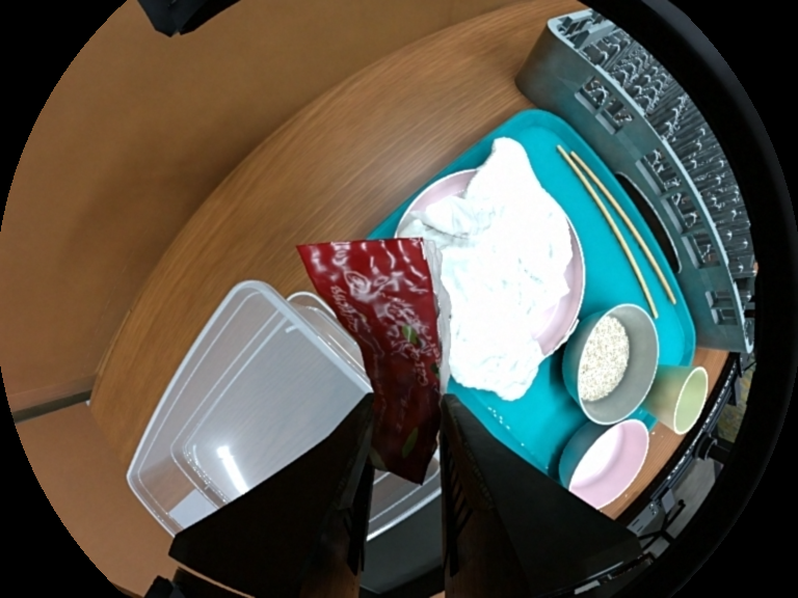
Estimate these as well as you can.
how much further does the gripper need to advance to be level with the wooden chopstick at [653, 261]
17.0 cm
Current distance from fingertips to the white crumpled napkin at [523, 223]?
18.6 cm
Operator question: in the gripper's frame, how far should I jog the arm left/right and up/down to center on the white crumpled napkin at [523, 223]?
right: 10.0 cm, up: 4.8 cm
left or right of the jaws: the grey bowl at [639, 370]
right
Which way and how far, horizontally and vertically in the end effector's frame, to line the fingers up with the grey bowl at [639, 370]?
right: 26.1 cm, down: 8.4 cm
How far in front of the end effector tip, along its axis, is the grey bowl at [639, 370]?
10.1 cm
